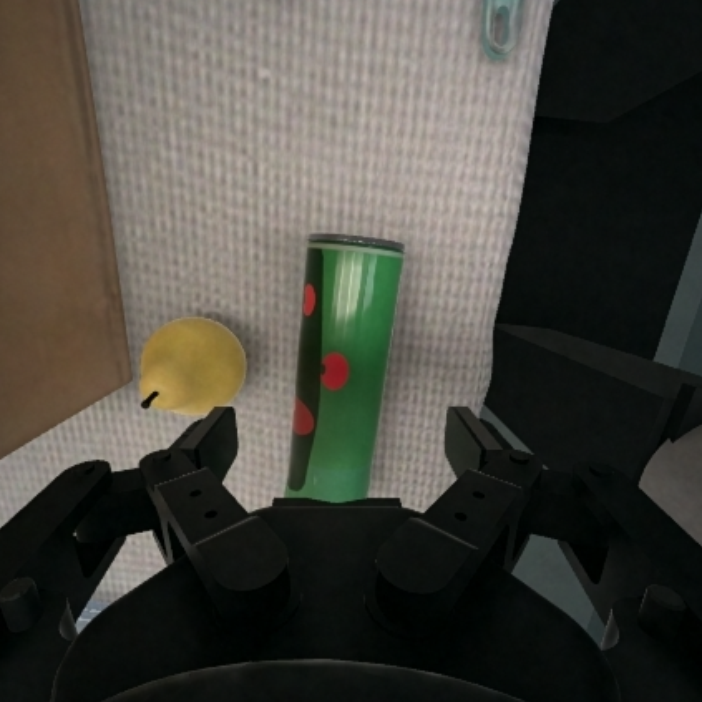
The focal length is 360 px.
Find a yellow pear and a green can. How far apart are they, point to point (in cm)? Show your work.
Yellow pear: pixel (185, 379), depth ≈ 22.8 cm
Green can: pixel (332, 286), depth ≈ 22.7 cm
Offset in the image plane ≈ 10.9 cm
Depth offset = 22.8 - 22.7 = 0.1 cm
Distance = √(offset in the image plane² + depth offset²) = √(10.9² + 0.1²) = 10.9 cm
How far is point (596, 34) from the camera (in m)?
0.459
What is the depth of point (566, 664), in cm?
5.1
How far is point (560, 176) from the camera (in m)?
0.766
